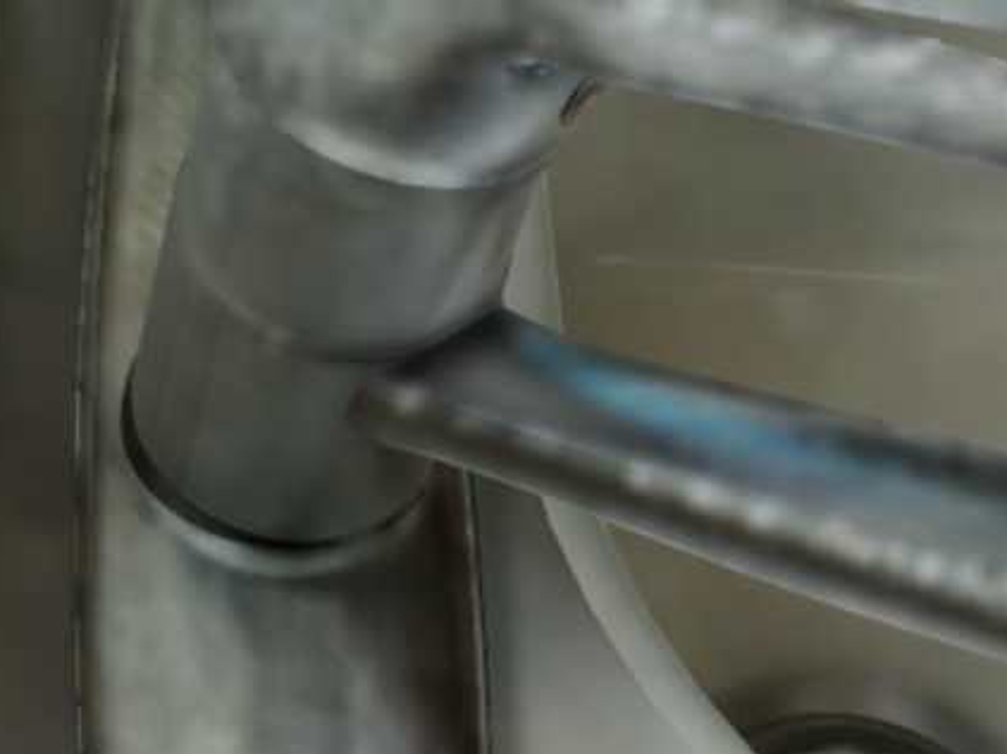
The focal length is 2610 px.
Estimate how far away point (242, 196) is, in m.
0.337
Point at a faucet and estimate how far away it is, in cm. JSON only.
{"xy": [204, 721], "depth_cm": 37.4}
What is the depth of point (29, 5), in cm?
46.2
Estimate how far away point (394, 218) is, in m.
0.329
